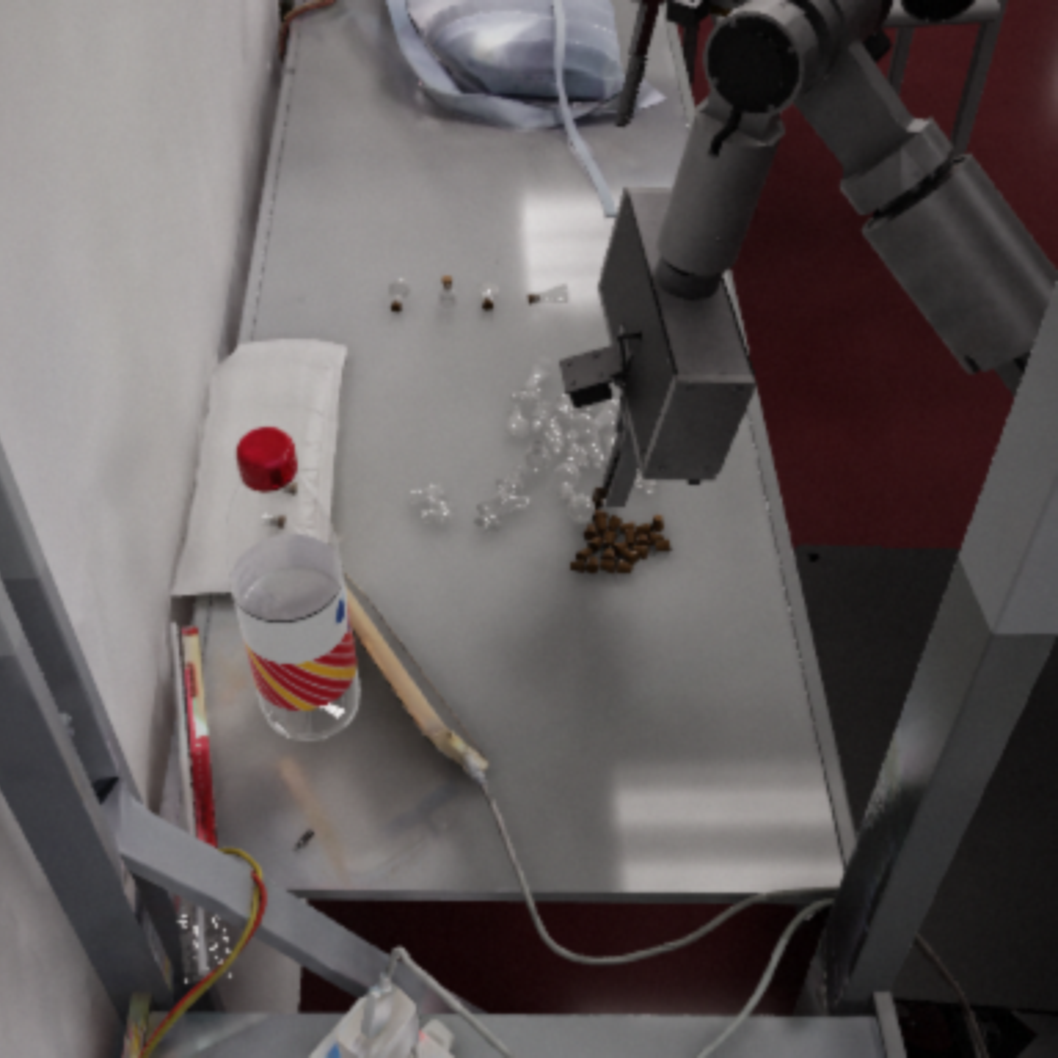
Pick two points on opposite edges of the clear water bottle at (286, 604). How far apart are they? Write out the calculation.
Physical size ≈ 6.3 cm
Opposite edges: (236, 614), (347, 592)
Apparent size = √((347 − 236)² + (614 − 592)²) = 113 px
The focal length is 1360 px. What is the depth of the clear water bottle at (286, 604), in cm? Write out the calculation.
Distance from the camera = focal length × physical size / apparent size = 1360 × 6.3 / 113 = 75.8 cm
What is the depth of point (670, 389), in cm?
70.3
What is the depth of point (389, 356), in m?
1.084
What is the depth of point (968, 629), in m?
0.512
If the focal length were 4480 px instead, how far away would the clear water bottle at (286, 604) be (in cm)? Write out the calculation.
Distance from the camera = focal length × physical size / apparent size = 4480 × 6.3 / 113 = 249.8 cm
